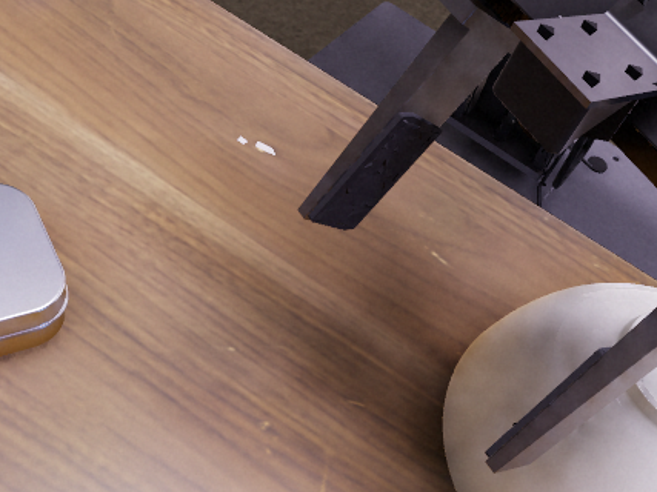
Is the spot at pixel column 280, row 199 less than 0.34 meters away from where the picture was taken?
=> No.
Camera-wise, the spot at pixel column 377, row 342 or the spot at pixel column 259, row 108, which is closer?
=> The spot at pixel column 377, row 342, by the look of it.
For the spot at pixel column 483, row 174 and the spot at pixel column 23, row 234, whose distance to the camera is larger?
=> The spot at pixel column 483, row 174 is further away.
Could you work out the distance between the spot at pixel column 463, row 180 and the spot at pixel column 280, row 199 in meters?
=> Roughly 0.089 meters.
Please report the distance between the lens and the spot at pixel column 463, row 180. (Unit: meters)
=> Roughly 0.457 meters.
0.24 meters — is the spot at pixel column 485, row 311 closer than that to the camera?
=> No.
